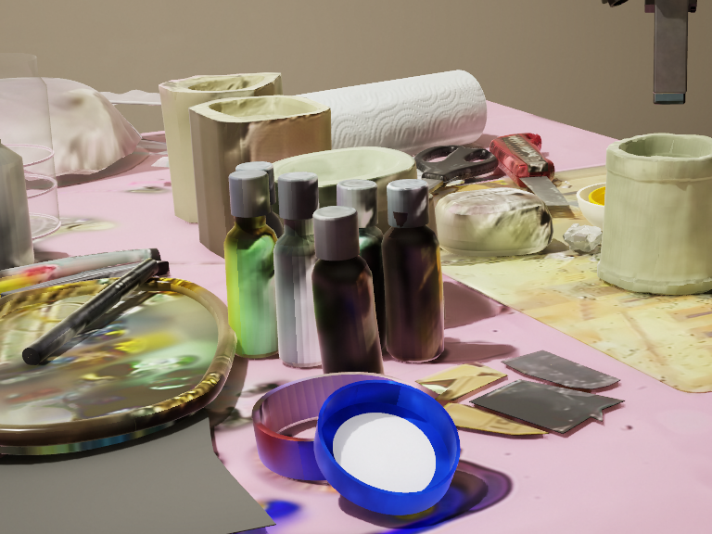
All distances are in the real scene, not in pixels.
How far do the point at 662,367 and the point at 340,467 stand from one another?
0.720ft

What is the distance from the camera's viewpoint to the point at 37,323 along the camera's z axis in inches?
31.35

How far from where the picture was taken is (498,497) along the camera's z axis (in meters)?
0.59

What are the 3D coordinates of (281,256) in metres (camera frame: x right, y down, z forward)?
(-0.037, -0.005, 0.724)

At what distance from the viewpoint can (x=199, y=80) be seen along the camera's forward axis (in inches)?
41.92

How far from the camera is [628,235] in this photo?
83.2 centimetres

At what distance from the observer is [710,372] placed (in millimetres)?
709

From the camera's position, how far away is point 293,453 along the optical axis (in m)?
0.60

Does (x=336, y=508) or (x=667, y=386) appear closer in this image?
(x=336, y=508)

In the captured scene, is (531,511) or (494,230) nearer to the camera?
(531,511)

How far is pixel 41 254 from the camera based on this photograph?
0.97 metres

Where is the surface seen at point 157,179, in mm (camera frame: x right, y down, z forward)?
(-159, -70, 1175)

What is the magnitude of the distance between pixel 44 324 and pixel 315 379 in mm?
199

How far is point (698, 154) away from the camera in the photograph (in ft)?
2.81

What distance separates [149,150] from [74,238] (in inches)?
11.66

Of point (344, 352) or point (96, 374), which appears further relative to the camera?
point (96, 374)

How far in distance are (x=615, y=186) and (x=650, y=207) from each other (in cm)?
2.7
